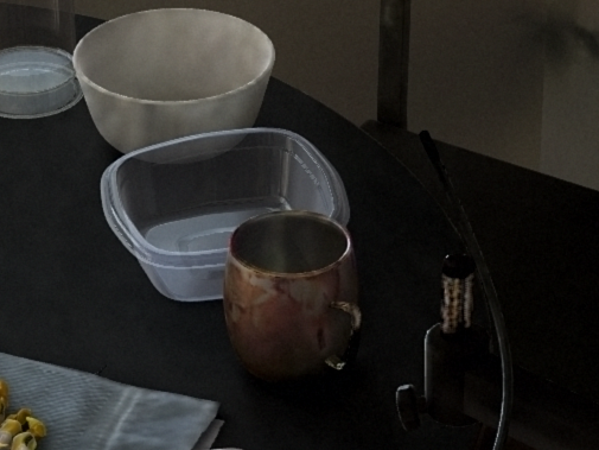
- Which of the reddish mug seen at (287, 337) and the clear glass mug seen at (13, 67) is the camera farther from?
- It would be the clear glass mug.
- Depth to the surface at (103, 112), please. No need to be exact.
- The surface at (103, 112) sits about 204 centimeters away.
- Please compare the white bowl seen at (171, 74) and the surface at (370, 436) and say which is nearer to the camera.
- The surface at (370, 436), by the look of it.
- How far is the surface at (40, 219) from where the picture was taken? No need to be exact.
- The surface at (40, 219) sits about 201 centimeters away.
